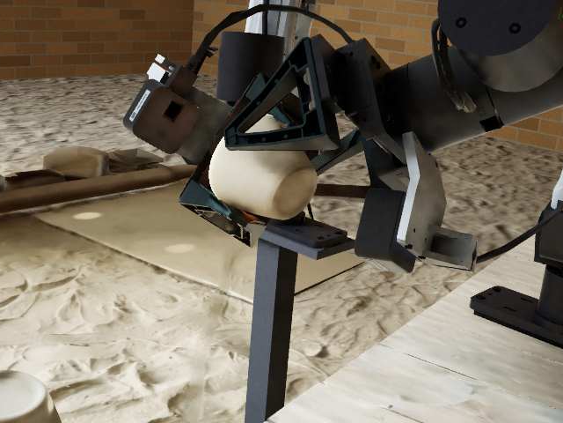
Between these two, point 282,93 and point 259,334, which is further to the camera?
point 259,334

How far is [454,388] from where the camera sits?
28.11 inches

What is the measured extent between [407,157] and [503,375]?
37.7 centimetres

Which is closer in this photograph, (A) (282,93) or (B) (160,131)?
(A) (282,93)

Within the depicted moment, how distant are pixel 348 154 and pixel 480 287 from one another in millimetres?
459

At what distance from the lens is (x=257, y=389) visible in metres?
1.170

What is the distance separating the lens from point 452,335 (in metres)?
0.821

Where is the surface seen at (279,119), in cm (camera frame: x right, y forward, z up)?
(-0.1, 51.8, 6.1)

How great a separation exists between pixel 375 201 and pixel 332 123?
0.166 ft

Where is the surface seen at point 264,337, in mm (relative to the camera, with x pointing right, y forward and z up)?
(-25, 1139, -184)

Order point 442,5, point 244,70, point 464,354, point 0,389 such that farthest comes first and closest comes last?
1. point 464,354
2. point 244,70
3. point 442,5
4. point 0,389

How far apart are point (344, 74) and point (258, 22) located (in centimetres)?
33.2

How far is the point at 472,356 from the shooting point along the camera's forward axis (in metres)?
0.778

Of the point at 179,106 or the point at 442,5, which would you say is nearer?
the point at 442,5

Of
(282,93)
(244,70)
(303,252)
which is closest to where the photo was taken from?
(282,93)

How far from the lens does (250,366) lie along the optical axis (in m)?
1.172

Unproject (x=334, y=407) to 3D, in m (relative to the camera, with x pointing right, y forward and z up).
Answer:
(0.045, 0.664, -0.167)

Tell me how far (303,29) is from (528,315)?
409 millimetres

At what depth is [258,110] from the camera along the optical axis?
0.478m

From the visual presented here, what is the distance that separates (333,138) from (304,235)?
60.6 centimetres

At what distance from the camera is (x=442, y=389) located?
0.710m

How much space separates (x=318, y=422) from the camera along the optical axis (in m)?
0.639

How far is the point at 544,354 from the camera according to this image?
0.796 meters
